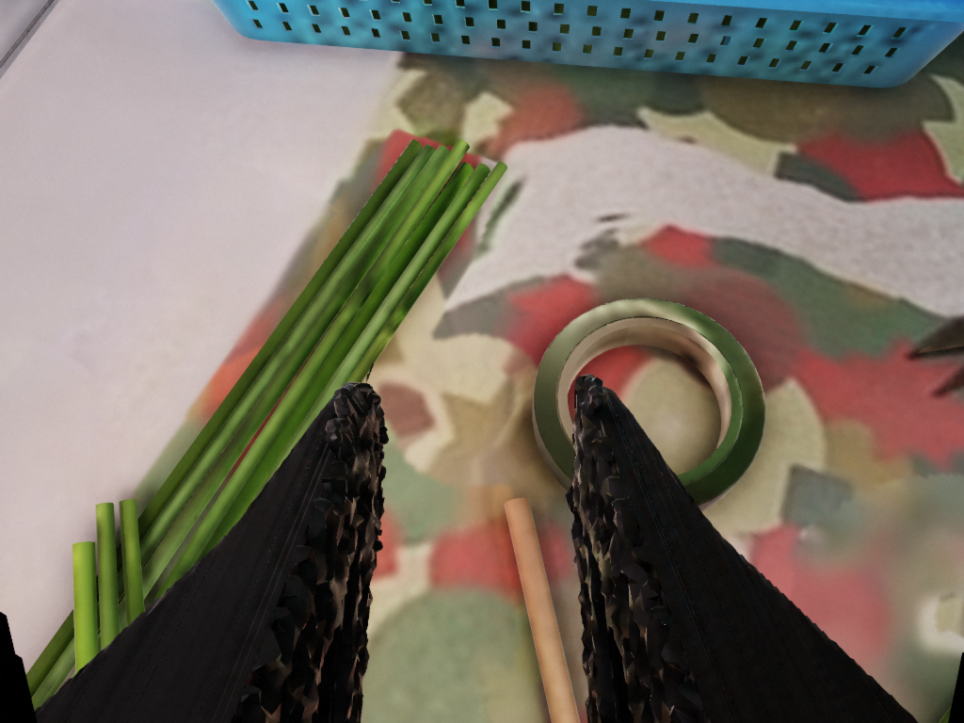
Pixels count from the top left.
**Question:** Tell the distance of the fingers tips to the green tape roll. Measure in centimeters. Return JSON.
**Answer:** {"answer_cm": 12.1}

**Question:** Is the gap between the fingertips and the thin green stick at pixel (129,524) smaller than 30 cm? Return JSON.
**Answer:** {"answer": true}

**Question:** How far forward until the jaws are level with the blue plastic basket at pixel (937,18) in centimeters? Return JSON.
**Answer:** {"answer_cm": 14.8}

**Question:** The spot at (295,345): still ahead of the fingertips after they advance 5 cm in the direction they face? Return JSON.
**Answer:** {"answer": true}

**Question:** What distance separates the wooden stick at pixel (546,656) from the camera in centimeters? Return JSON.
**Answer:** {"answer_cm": 21.5}

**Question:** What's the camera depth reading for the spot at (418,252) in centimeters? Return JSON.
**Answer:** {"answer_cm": 26.5}

